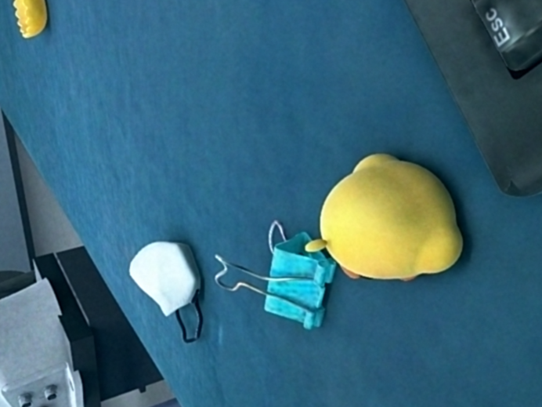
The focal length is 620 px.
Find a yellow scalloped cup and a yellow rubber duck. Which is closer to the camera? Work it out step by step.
Yellow scalloped cup: pixel (30, 8), depth ≈ 50.1 cm
Yellow rubber duck: pixel (374, 214), depth ≈ 15.2 cm
Comparison: 15.2 < 50.1
Answer: yellow rubber duck
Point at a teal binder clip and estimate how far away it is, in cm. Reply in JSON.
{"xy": [289, 275], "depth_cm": 22.3}
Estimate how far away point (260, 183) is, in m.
0.250
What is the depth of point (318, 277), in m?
0.215
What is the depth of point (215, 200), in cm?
29.5
